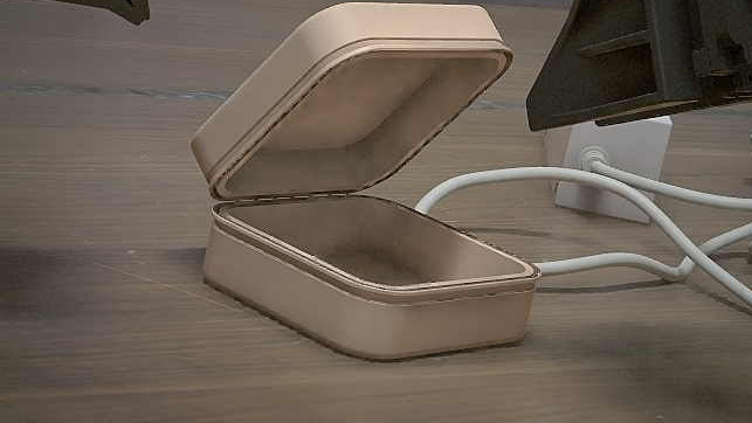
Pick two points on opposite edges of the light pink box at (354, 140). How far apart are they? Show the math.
Physical span ≈ 12.5 cm
Edges: (337, 4), (383, 358)
Span in pixels = √((383 - 337)² + (358 - 4)²) = 357 px
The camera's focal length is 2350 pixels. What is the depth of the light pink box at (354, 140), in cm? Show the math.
Distance from the camera = focal length × physical span / span in pixels = 2350 × 12.5 / 357 = 82.3 cm
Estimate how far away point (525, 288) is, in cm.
87.0
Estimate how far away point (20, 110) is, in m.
1.06
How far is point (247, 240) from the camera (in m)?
0.85
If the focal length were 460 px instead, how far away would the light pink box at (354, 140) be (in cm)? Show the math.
Distance from the camera = focal length × physical span / span in pixels = 460 × 12.5 / 357 = 16.1 cm
